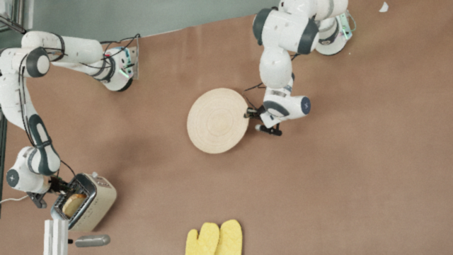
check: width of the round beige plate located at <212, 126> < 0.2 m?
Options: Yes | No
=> No
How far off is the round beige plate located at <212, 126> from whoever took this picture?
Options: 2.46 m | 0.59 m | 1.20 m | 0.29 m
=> 2.46 m
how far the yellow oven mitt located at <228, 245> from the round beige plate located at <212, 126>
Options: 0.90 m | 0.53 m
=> 0.53 m
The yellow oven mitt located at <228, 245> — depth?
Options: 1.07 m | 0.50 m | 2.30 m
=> 2.30 m
